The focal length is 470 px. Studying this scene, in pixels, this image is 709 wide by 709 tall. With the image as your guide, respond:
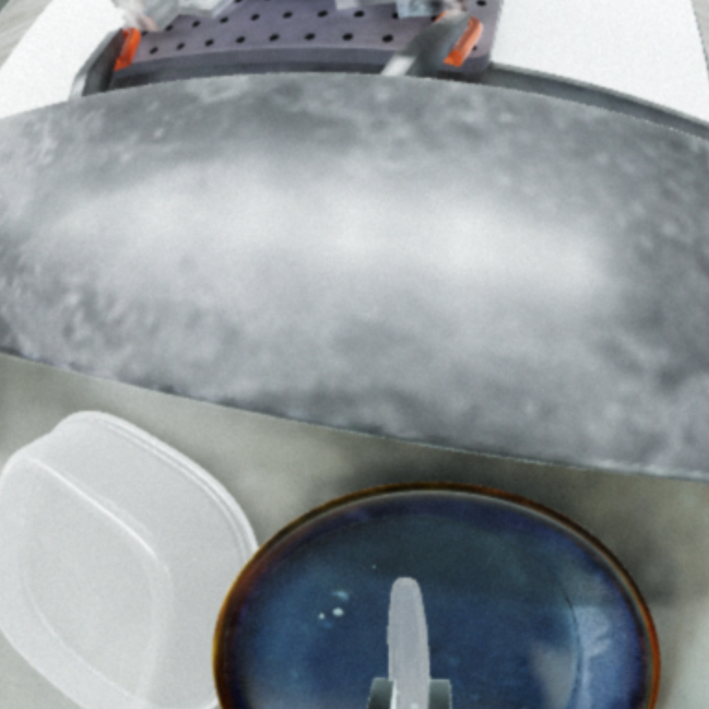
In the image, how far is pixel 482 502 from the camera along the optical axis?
0.609ft

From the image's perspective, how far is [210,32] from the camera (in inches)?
10.67

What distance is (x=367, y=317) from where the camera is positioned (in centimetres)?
9.0

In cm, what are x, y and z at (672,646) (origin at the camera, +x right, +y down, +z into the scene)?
(14.4, 13.9, 15.1)

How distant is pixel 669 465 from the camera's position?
0.240 ft

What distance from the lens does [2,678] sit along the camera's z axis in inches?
9.43

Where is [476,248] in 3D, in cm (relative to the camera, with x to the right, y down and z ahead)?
(2.4, -2.1, 8.9)

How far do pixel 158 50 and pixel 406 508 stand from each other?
349mm

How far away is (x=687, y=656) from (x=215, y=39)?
17.76 inches

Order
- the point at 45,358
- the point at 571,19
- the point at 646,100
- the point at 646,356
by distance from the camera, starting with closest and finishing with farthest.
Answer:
the point at 646,356 → the point at 45,358 → the point at 646,100 → the point at 571,19

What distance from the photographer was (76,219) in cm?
11.1

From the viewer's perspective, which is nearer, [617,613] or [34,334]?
[34,334]

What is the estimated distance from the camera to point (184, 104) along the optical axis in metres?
0.113

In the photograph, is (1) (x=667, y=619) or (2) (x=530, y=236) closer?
(2) (x=530, y=236)

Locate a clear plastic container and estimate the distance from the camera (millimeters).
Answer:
(132, 617), 172 millimeters

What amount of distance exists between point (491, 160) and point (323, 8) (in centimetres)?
25.9

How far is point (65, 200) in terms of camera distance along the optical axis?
113 mm

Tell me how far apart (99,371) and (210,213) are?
0.145ft
